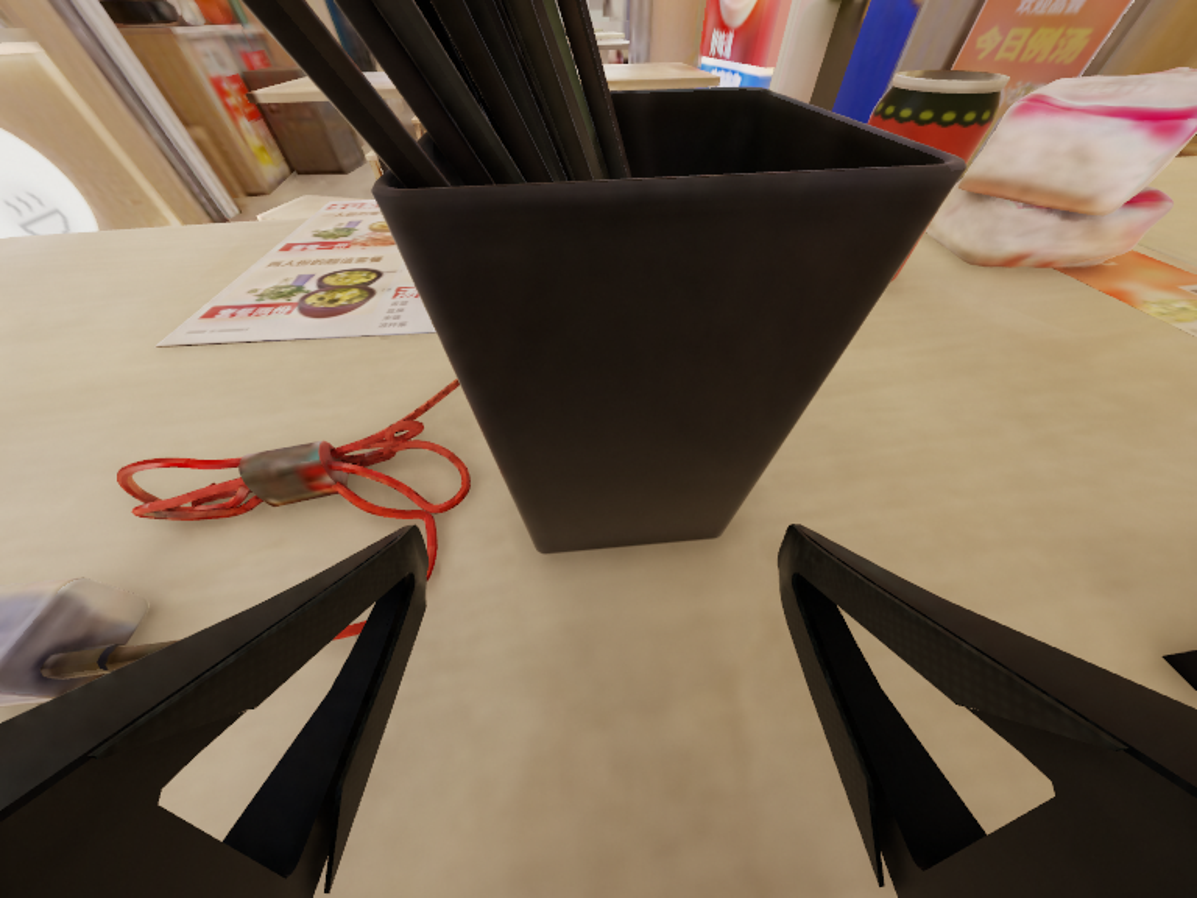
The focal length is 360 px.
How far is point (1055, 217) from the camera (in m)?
0.27
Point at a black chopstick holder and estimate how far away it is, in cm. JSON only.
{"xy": [681, 345], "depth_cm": 7.2}
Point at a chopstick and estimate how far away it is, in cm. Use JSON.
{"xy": [306, 30], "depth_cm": 4.2}
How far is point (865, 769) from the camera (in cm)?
6.8
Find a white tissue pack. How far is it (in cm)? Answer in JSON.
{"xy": [1073, 162], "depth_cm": 25.6}
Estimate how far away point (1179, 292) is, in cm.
27.4
